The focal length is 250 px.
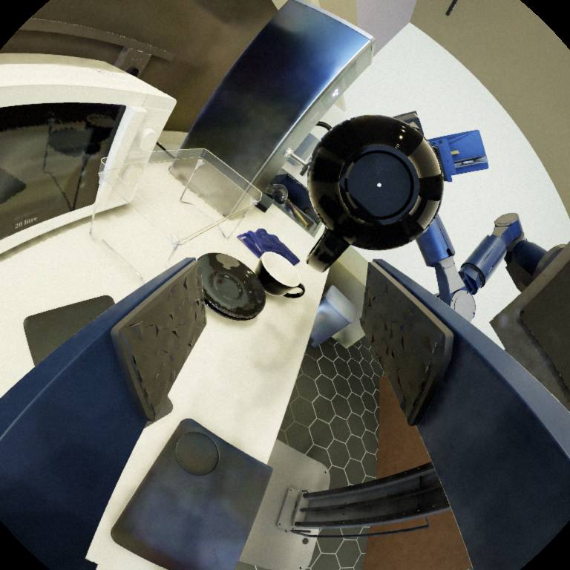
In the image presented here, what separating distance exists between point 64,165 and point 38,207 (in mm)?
75

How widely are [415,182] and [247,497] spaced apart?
0.369 m

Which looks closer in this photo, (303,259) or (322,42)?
(322,42)

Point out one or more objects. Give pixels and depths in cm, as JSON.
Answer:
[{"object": "tall appliance", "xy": [271, 90], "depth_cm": 50.4}, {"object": "clear riser", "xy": [200, 205], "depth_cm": 40.5}, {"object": "black cup", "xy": [376, 208], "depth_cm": 13.3}, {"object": "dark rectangular slab", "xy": [188, 481], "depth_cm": 22.0}]

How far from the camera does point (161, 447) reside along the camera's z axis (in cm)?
24.0

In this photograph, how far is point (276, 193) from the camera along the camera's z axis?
46.93 inches

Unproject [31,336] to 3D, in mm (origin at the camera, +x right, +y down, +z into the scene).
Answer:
(-318, 65, 201)

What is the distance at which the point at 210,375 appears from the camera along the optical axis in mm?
358

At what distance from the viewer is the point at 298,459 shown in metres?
0.868

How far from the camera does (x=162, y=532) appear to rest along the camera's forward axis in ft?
0.509

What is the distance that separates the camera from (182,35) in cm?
43.5

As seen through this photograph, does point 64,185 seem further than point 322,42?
No

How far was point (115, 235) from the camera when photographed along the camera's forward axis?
403mm

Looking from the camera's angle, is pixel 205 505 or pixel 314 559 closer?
pixel 205 505

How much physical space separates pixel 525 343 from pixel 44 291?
702mm

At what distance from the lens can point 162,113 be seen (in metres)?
0.342

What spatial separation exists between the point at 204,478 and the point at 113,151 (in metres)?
0.487

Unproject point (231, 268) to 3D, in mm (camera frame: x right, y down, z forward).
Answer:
(-111, -35, 524)
